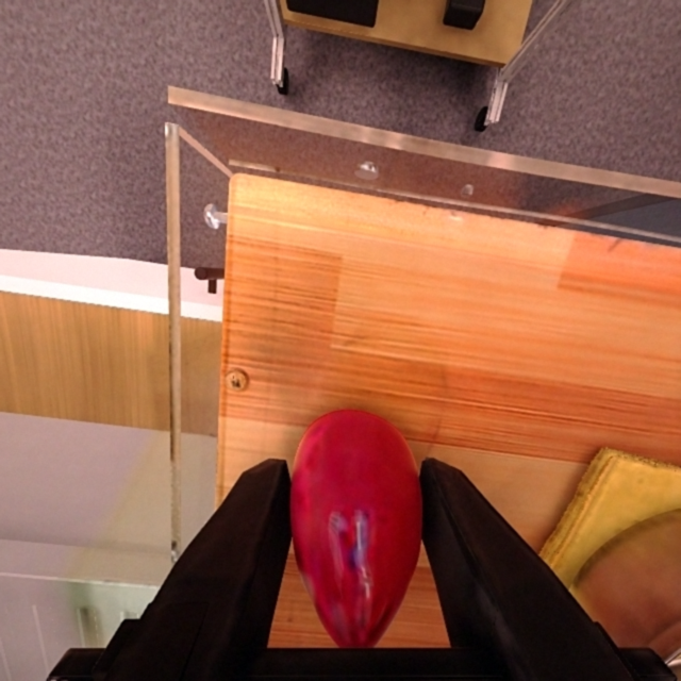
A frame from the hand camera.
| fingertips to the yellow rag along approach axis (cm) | 0.8 |
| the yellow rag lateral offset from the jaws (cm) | right 9.8 |
